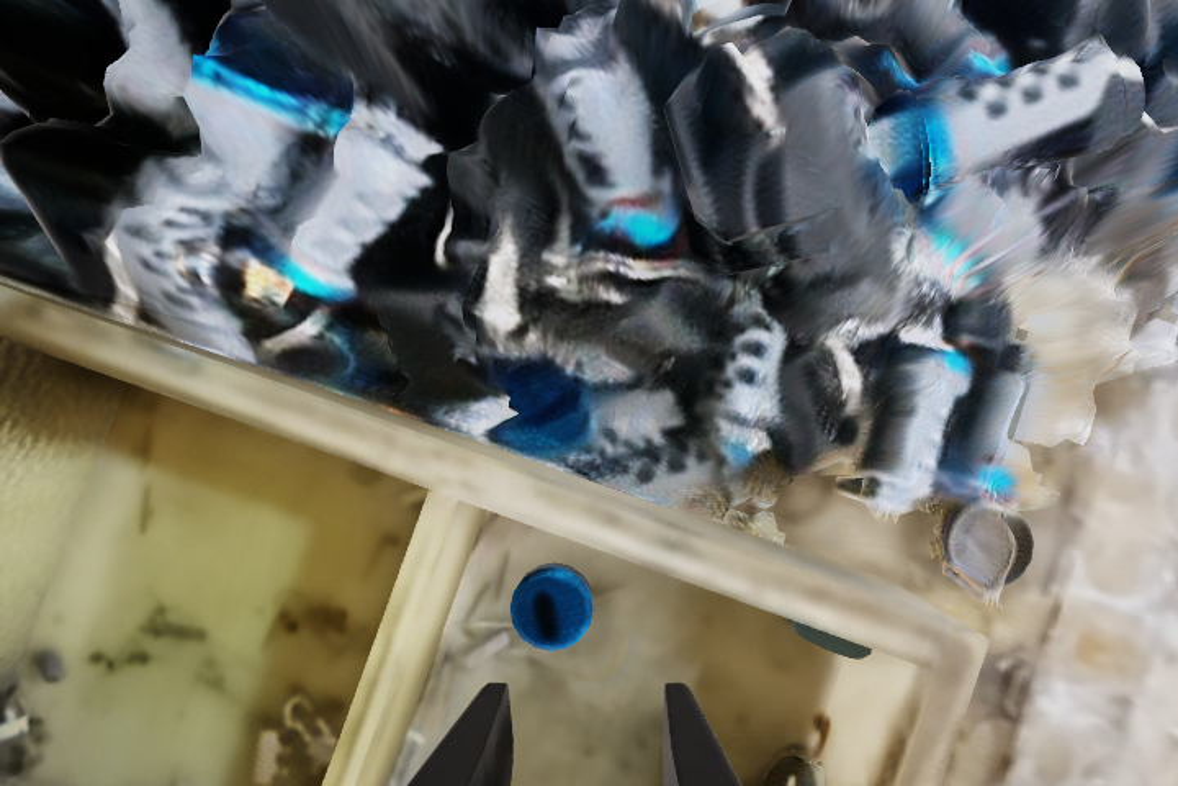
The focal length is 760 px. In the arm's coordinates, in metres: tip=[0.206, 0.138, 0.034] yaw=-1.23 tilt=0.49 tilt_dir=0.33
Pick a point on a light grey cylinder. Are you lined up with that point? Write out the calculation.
Light grey cylinder: at (1034, 118)
Spot straight below the gripper: (597, 634)
Error right in the image ≈ 0.057 m
Error up in the image ≈ 0.081 m
Image right, in the arm's axes = (cos(yaw), sin(yaw)) = (cos(-1.23), sin(-1.23)) = (0.334, -0.942)
Image up, in the arm's axes = (-sin(yaw), cos(yaw)) = (0.942, 0.334)
Move = error right × image right + error up × image up = 0.057 × (0.334, -0.942) + 0.081 × (0.942, 0.334) = (0.095, -0.027) m
New position = tip + move = (0.206, 0.138) + (0.095, -0.027) = (0.301, 0.111) m
Length of the move = √(0.095² + (-0.027)²) = 0.099 m
Lined up (within 0.02 m)? 0.099 ≥ 0.02, so no
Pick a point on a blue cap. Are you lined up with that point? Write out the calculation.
Blue cap: at (548, 591)
Spot straight below the gripper: (597, 634)
Error right in the image ≈ -0.009 m
Error up in the image ≈ 0.011 m
Image right, in the arm's axes = (cos(yaw), sin(yaw)) = (cos(-1.23), sin(-1.23)) = (0.334, -0.942)
Image up, in the arm's axes = (-sin(yaw), cos(yaw)) = (0.942, 0.334)
Move = error right × image right + error up × image up = -0.009 × (0.334, -0.942) + 0.011 × (0.942, 0.334) = (0.007, 0.012) m
New position = tip + move = (0.206, 0.138) + (0.007, 0.012) = (0.213, 0.150) m
Length of the move = √(0.007² + 0.012²) = 0.014 m
Lined up (within 0.02 m)? 0.014 < 0.02, so yes
